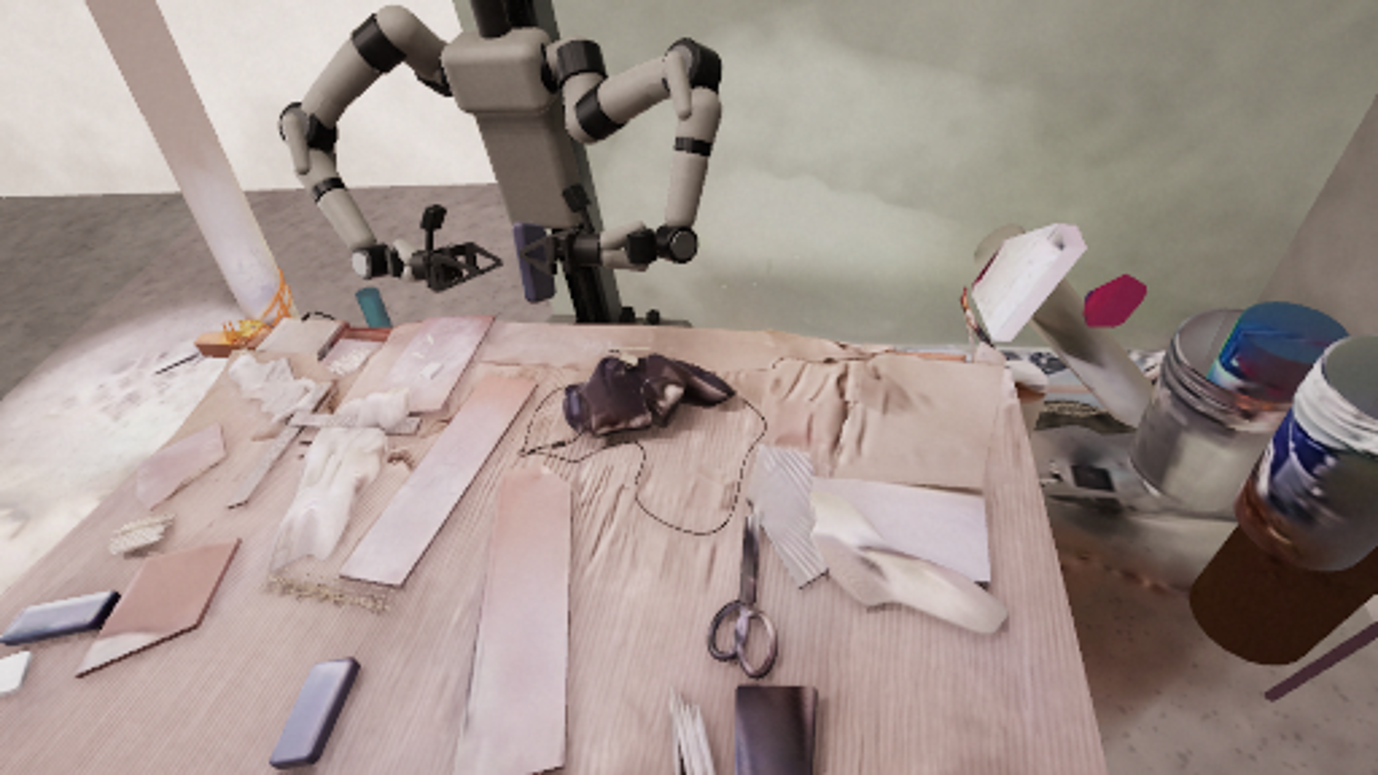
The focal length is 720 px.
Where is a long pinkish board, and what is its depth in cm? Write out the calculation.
Pixel: (466, 453)
Endpoints: (368, 583), (519, 379)
Size in the image = √((519 − 368)² + (583 − 379)²) = 254 px
Actual size ≈ 44.6 cm
Depth = focal length × actual size / size in the image = 720 × 44.6 / 254 = 126.4 cm
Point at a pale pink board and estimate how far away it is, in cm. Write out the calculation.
Pixel: (523, 641)
Endpoints: (479, 617), (570, 624)
Size in the image = √((570 − 479)² + (624 − 617)²) = 91 px
Actual size ≈ 12.9 cm
Depth = focal length × actual size / size in the image = 720 × 12.9 / 91 = 102.1 cm
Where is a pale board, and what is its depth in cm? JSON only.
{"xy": [962, 542], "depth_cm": 100.1}
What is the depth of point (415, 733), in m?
0.895
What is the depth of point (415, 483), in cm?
119.4
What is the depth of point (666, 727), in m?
0.868
